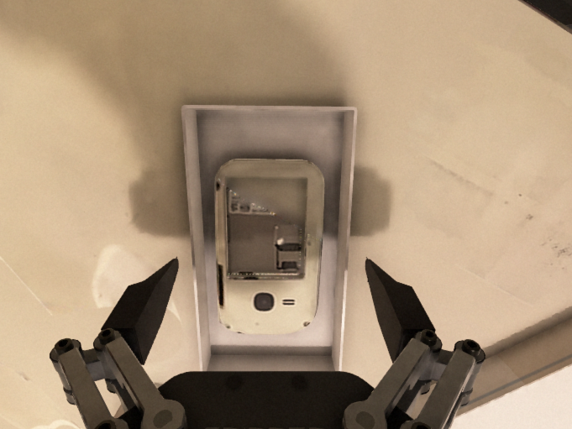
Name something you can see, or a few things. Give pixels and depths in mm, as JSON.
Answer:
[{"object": "white phone", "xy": [244, 264], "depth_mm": 192}]

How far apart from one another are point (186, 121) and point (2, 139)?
0.375ft

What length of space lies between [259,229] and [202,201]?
0.04 metres

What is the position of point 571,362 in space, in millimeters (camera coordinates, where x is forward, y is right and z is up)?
(205, 168, -87)

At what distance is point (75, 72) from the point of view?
18.0cm

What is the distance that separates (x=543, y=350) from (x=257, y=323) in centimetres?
18.2

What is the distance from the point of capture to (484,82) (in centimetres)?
18.8

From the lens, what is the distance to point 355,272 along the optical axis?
0.22 metres

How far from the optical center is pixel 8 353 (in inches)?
8.88

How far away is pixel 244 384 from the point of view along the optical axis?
10.3 cm

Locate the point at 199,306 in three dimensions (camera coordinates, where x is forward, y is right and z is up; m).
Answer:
(0.193, -0.049, -0.053)

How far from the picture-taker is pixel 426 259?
21.6 cm

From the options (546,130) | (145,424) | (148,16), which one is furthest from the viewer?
(546,130)

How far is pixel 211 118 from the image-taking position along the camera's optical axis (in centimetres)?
18.6

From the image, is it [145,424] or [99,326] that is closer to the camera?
[145,424]

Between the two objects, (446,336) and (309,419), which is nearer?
(309,419)

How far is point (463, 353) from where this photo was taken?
108 millimetres
